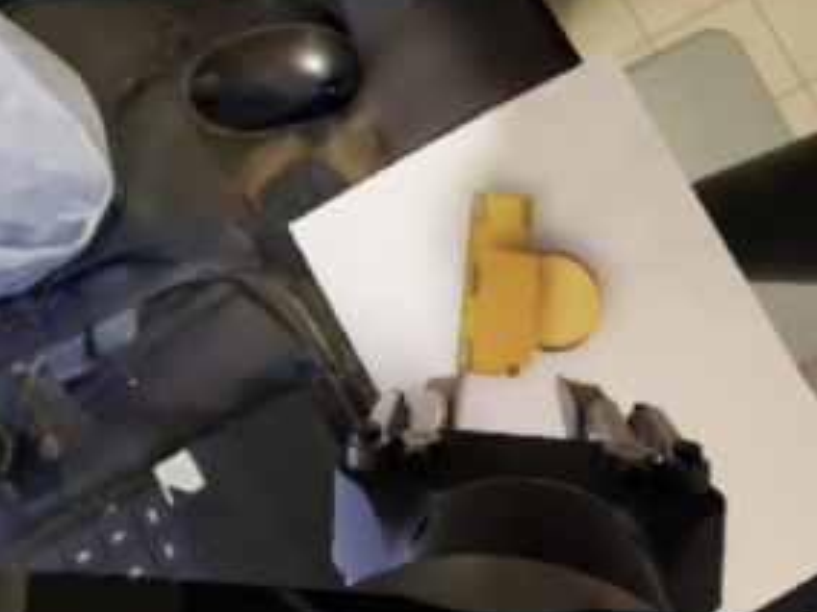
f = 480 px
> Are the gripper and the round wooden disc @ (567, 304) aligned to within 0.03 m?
no
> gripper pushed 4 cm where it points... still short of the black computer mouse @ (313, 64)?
no
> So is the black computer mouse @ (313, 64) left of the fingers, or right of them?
left
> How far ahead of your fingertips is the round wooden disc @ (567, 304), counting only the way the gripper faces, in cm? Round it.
~4 cm
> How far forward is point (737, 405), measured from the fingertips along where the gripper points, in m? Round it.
~0.05 m
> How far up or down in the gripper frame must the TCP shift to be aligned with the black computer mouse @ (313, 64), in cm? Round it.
up 16 cm
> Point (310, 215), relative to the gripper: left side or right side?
left
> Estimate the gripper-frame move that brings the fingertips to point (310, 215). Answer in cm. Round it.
left 12 cm, up 8 cm and forward 4 cm
